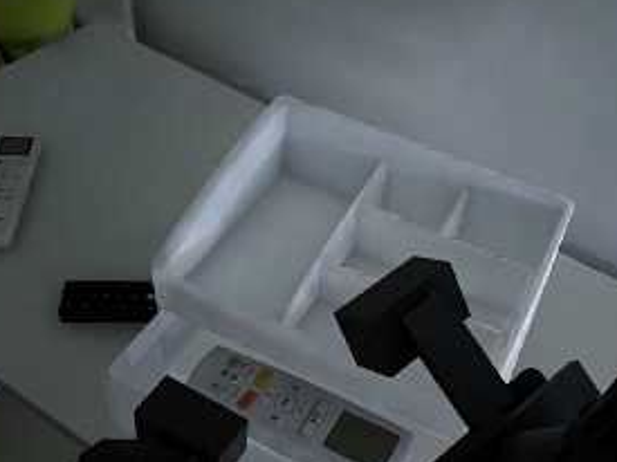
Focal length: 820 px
nearest pick (pixel x=326, y=350, the white remote seen at x=7, y=187): Pixel x=326, y=350.
camera-nearest of the black remote seen at x=90, y=294 and pixel x=14, y=151: The black remote seen at x=90, y=294.
direct distance the white remote seen at x=7, y=187–pixel x=351, y=449: 53 centimetres.
closer to camera (pixel x=429, y=427 vs pixel x=443, y=317): Pixel x=443, y=317.
measured distance pixel x=14, y=151 to pixel x=326, y=350: 57 centimetres.
